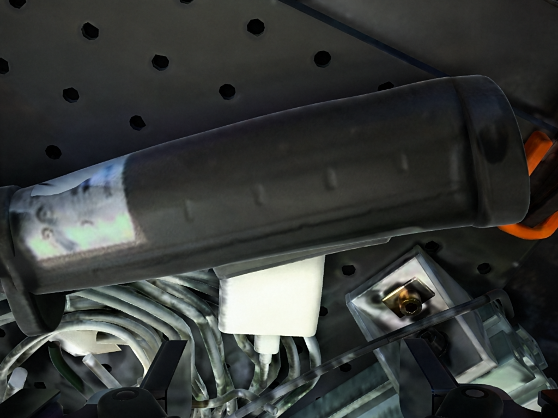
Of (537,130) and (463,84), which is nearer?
(463,84)

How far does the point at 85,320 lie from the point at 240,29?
0.437ft

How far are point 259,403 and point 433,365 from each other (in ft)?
0.422

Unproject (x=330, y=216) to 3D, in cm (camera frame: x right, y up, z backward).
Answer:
(1.6, -0.2, -19.8)

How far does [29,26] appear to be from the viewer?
0.715 ft

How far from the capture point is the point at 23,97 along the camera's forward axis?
231 mm

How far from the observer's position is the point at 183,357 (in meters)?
0.173

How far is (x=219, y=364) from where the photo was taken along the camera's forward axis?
283 millimetres

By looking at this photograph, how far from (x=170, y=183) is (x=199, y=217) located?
0.014 metres

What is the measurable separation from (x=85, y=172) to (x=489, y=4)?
0.148m

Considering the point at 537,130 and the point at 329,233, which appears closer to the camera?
the point at 329,233

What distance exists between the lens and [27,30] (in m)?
0.219

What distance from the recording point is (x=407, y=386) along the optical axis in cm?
17.5

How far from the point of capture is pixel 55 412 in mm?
131

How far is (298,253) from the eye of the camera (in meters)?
0.216

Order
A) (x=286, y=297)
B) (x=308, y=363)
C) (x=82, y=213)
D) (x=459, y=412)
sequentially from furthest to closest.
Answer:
(x=308, y=363), (x=286, y=297), (x=82, y=213), (x=459, y=412)

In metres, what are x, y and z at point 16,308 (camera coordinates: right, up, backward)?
(-0.085, -0.032, -0.207)
